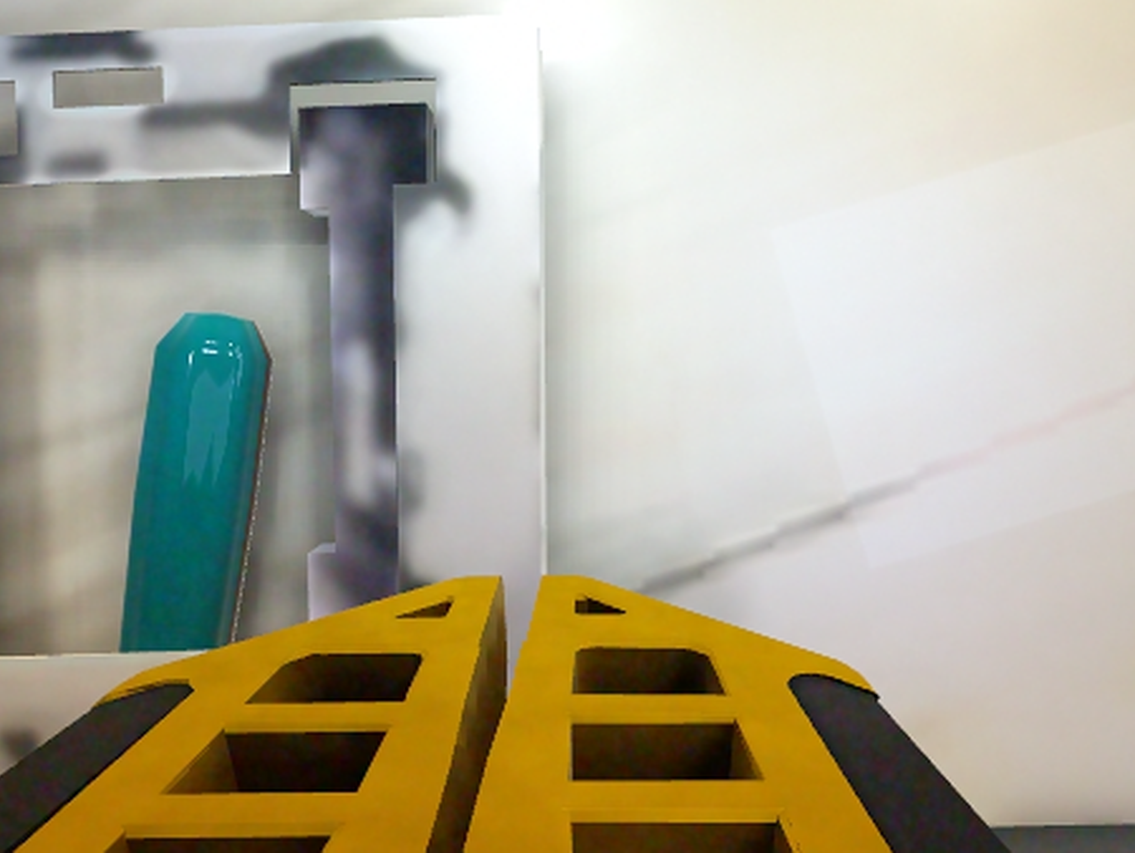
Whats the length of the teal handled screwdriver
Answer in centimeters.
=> 6.3 centimetres.
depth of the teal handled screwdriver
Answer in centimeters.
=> 15.0 centimetres.
